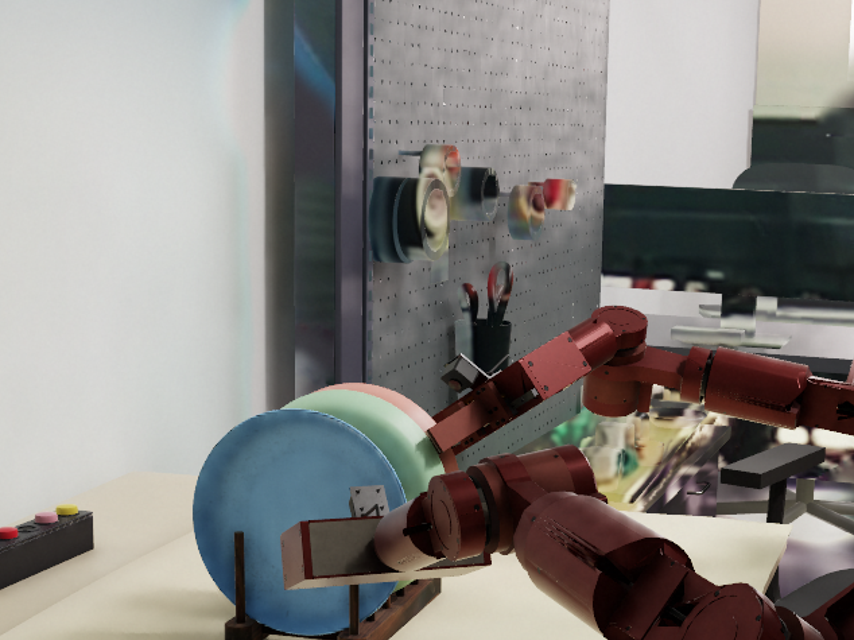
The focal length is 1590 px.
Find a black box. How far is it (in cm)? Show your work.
Position in the image: (10, 559)
Edges: (14, 527), (33, 575)
Size in pixels = sqrt((33 - 14)**2 + (575 - 527)**2) = 52 px
Actual size ~ 5.1 cm
Depth = focal length * actual size / size in pixels = 1590 * 5.1 / 52 = 155.9 cm
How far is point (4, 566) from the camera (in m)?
1.481
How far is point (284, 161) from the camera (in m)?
2.380
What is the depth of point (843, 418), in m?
1.581
